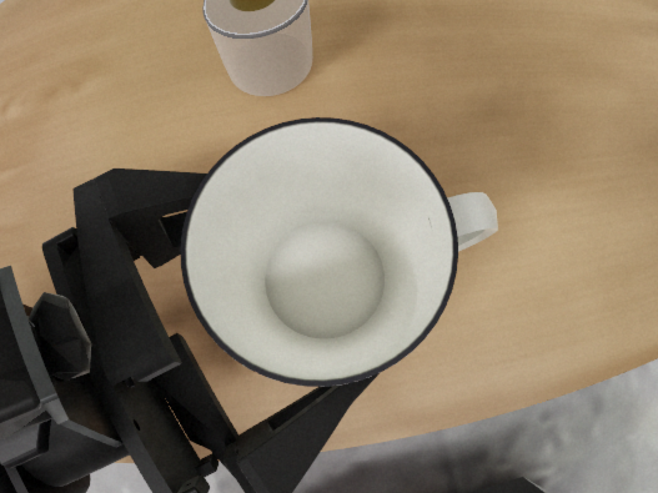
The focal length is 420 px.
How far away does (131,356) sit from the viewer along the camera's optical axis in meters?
0.12

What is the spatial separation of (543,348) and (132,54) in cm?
40.1

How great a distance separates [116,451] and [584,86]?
401mm

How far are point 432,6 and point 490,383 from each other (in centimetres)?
30.4

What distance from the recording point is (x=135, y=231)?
14.5 cm

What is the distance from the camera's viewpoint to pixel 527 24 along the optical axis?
1.008 feet

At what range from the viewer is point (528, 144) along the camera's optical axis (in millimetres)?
283

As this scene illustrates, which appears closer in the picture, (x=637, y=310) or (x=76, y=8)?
(x=637, y=310)

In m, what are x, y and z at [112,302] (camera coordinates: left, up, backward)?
(0.069, -0.018, -0.120)

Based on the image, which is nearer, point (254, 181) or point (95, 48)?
point (254, 181)

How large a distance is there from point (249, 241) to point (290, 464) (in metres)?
0.10

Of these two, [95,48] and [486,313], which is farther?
[95,48]

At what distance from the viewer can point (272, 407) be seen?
251mm

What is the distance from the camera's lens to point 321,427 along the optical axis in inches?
5.03

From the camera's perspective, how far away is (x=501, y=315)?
0.850 ft

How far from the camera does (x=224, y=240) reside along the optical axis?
147 millimetres

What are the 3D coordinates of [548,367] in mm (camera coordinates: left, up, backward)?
(-150, -84, -251)

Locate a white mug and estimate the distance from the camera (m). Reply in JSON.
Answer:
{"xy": [314, 227], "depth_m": 0.209}

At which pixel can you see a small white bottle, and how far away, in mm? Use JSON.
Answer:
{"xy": [269, 45], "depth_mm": 234}
